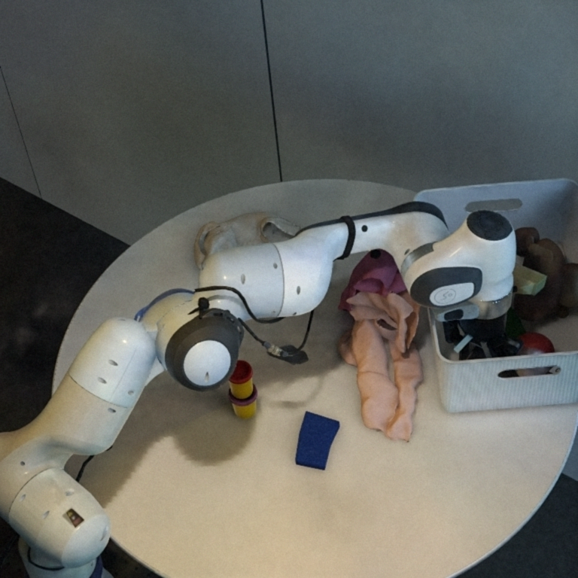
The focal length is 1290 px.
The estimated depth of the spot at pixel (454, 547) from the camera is 201 cm.
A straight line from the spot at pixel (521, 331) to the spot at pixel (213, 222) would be 61 cm long.
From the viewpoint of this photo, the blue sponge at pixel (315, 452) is 212 cm away.
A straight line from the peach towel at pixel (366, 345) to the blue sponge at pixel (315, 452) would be 21 cm long.
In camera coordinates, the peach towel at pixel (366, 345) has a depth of 221 cm.
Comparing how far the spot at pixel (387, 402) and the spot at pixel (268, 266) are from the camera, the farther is the spot at pixel (387, 402).
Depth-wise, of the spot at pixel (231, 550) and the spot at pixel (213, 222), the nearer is the spot at pixel (231, 550).
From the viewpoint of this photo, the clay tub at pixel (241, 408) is 216 cm away.
